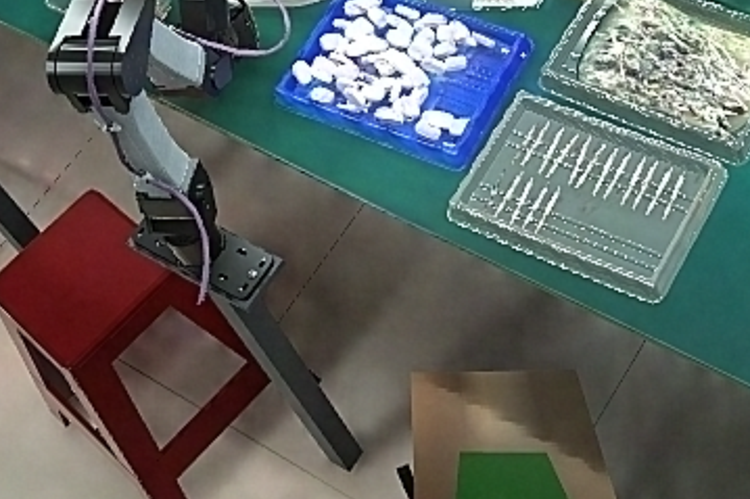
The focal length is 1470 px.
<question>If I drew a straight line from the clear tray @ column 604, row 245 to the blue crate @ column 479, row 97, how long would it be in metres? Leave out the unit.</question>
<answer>0.29</answer>
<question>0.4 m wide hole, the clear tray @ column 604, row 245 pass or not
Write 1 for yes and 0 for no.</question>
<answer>1</answer>
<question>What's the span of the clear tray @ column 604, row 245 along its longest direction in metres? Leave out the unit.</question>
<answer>0.30</answer>
